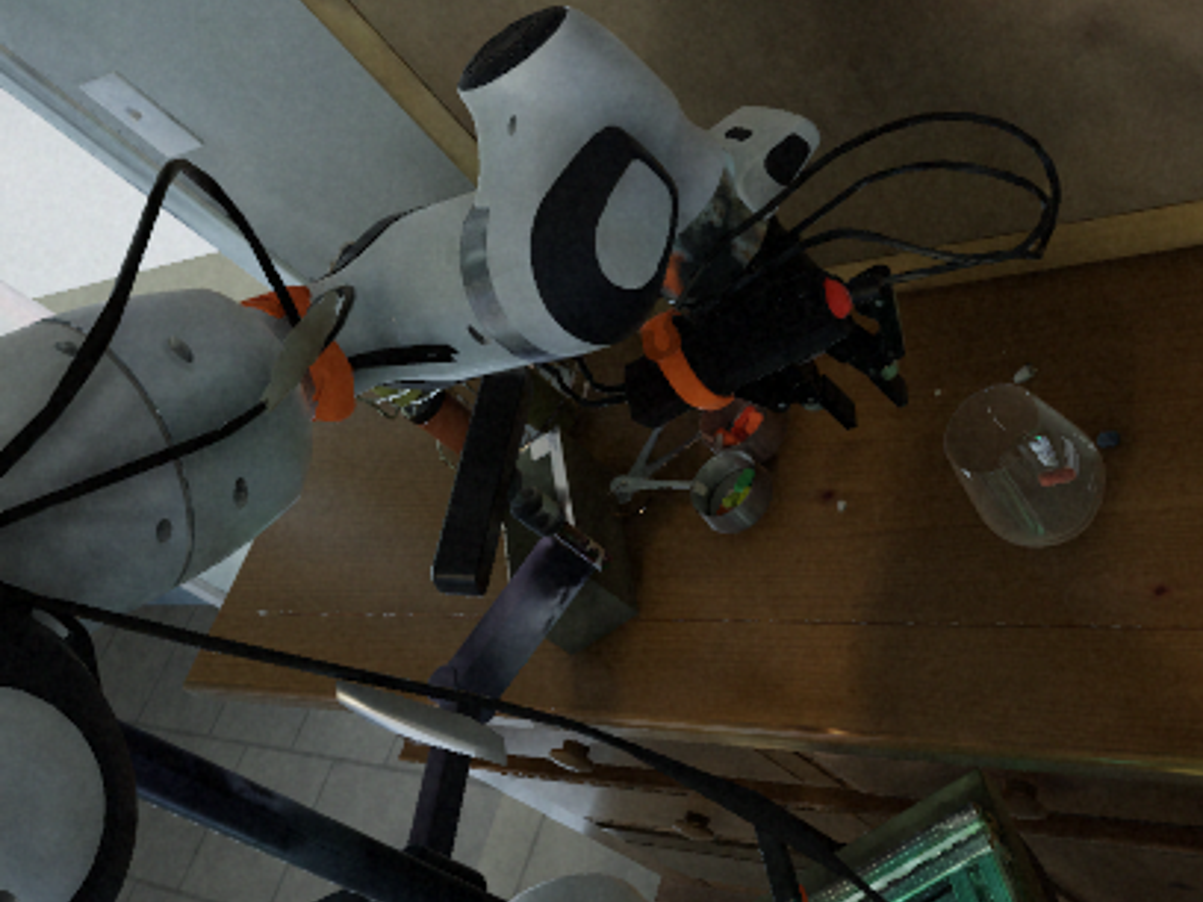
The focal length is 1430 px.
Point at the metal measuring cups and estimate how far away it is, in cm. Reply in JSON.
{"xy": [709, 490], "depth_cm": 119.2}
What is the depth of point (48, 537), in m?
0.458
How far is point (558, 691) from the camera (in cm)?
117.1
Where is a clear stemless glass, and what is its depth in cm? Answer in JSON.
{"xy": [1006, 484], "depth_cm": 90.6}
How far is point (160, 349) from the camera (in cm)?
50.7
